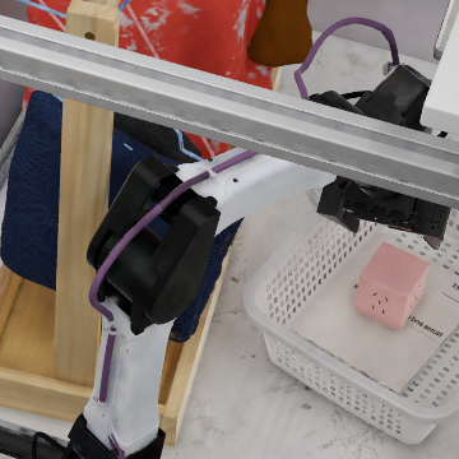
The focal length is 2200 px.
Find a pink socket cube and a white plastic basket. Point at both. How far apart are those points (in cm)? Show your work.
Pink socket cube: pixel (379, 284), depth ≈ 241.9 cm
White plastic basket: pixel (254, 310), depth ≈ 234.2 cm
Difference across the image ≈ 14.7 cm
Depth difference = 241.9 - 234.2 = 7.7 cm
Distance = √(difference across the image² + depth difference²) = √(14.7² + 7.7²) = 16.6 cm
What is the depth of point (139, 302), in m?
2.00
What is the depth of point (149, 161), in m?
2.00
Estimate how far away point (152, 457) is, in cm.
219.8
